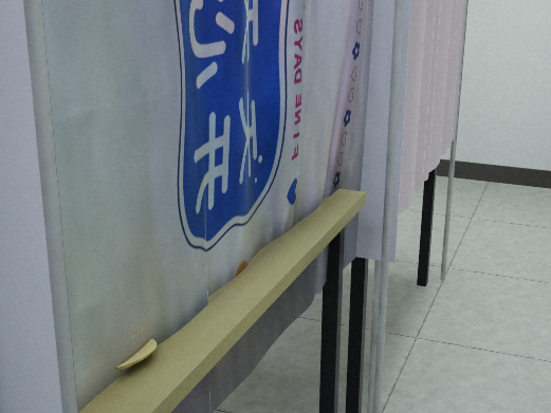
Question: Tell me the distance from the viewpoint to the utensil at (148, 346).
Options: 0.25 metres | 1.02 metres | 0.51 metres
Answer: 1.02 metres

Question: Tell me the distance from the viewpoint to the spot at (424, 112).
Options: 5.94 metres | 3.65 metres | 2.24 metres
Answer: 2.24 metres

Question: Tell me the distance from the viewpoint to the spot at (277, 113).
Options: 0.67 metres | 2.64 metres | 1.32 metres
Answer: 1.32 metres

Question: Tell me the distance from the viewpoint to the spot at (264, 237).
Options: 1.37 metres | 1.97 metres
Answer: 1.37 metres

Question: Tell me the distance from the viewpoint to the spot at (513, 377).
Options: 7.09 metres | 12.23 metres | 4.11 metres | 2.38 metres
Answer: 2.38 metres

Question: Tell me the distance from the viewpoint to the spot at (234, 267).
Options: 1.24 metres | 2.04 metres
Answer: 1.24 metres

